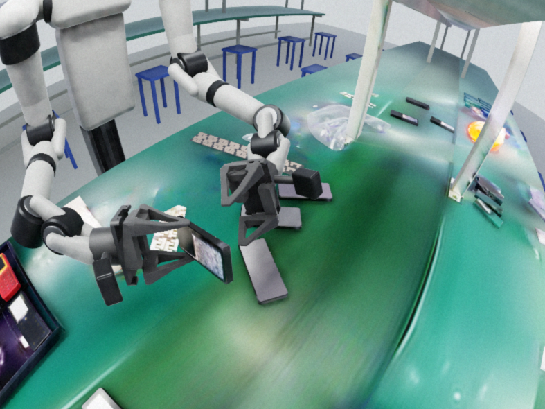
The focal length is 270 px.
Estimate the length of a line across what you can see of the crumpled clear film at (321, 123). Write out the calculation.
Physical size ≈ 13.1 cm
Edge pixels: (307, 121), (346, 129)
Size in the image = √((346 − 307)² + (129 − 121)²) = 40 px
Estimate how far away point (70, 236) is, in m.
0.302
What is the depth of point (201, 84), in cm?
57.9
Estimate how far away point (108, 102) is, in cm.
58.9
